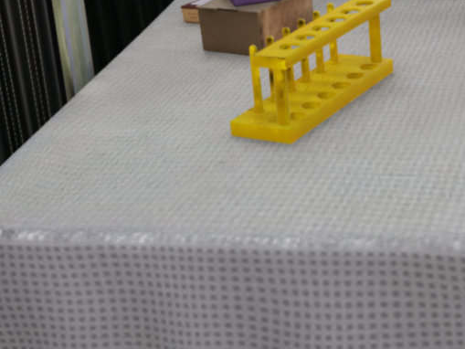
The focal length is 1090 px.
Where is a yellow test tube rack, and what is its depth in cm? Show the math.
Pixel: (273, 114)
Endpoints: (292, 32), (336, 111)
Size in the image = √((336 - 292)² + (111 - 32)²) = 90 px
True size ≈ 9.0 cm
Distance from the camera = focal length · true size / size in the image = 1090 · 9.0 / 90 = 109.0 cm
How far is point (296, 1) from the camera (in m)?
1.289
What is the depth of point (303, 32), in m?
1.034
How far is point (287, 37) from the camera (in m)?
1.022
